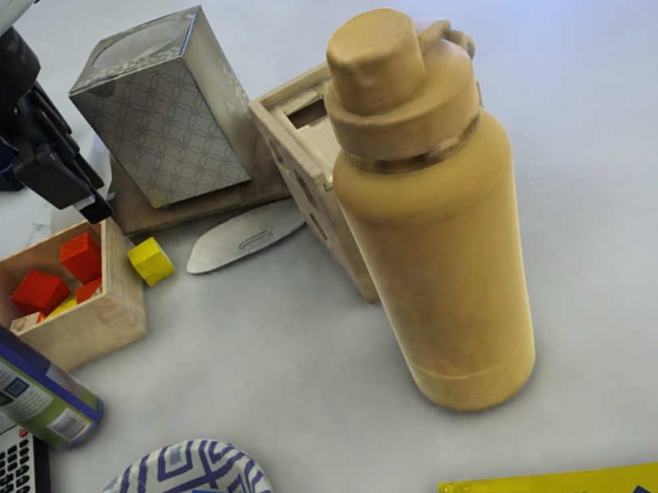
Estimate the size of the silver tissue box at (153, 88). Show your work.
Physical size ≈ 16.4 cm
Endpoints: (124, 31), (206, 192)
Size in the image = √((206 - 124)² + (192 - 31)²) = 181 px
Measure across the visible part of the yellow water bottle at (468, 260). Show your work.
Physical size ≈ 8.4 cm
Endpoints: (376, 289), (521, 245)
Size in the image = √((521 - 376)² + (289 - 245)²) = 152 px
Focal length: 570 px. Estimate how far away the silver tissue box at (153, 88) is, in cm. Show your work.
Distance from the camera = focal length · physical size / size in the image = 570 · 16.4 / 181 = 51.6 cm
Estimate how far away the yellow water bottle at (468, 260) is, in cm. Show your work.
Distance from the camera = focal length · physical size / size in the image = 570 · 8.4 / 152 = 31.5 cm
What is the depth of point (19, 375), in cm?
41.7
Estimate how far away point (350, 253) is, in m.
0.444
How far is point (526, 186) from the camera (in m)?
0.532
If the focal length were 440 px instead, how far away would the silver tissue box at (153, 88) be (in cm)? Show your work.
Distance from the camera = focal length · physical size / size in the image = 440 · 16.4 / 181 = 39.9 cm
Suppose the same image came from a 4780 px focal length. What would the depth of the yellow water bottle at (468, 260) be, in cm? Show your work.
Distance from the camera = focal length · physical size / size in the image = 4780 · 8.4 / 152 = 264.2 cm
